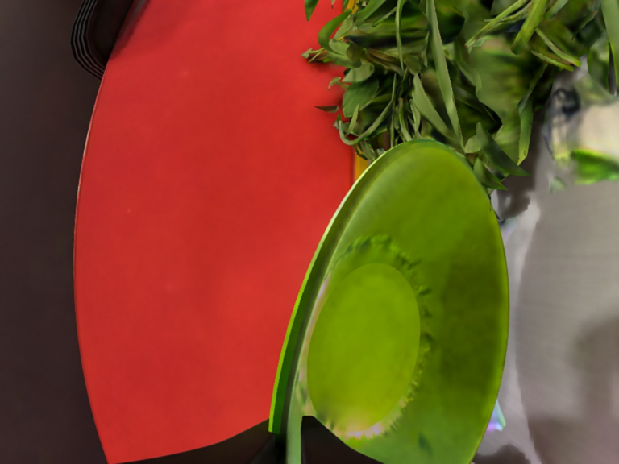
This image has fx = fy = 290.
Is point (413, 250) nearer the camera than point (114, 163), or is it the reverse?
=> Point (413, 250)
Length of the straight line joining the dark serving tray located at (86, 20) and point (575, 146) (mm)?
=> 506 mm
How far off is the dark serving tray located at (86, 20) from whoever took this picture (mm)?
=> 224 mm
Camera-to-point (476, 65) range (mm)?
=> 119 mm
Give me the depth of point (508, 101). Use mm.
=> 128 mm
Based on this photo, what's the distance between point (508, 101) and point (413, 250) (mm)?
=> 106 mm
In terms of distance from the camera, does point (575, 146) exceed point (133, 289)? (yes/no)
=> No
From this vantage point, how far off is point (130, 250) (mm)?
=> 251 mm
